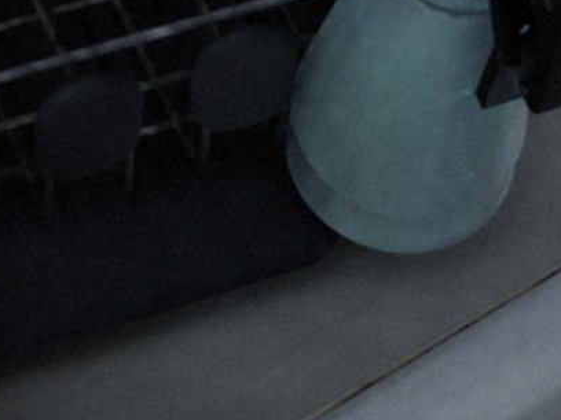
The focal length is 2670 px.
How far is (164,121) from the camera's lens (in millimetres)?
1063

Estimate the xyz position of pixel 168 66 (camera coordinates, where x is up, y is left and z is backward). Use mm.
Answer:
(58, 45, -1081)

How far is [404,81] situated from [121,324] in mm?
166

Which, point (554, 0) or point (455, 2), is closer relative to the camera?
point (554, 0)

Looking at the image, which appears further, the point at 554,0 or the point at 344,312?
the point at 344,312

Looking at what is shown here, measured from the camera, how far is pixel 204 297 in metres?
1.010

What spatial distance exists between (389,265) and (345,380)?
5.8cm

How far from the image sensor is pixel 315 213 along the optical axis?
3.315ft

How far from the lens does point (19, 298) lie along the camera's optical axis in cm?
100.6

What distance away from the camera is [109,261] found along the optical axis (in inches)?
40.08

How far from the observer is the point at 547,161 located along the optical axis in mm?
1080

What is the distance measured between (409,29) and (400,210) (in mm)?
110

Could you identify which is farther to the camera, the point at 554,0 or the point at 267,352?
the point at 267,352

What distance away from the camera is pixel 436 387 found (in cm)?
98.8

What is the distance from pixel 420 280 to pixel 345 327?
0.037 meters

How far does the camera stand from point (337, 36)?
92.9 cm

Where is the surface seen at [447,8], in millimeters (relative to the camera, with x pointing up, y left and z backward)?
(66, -55, -871)
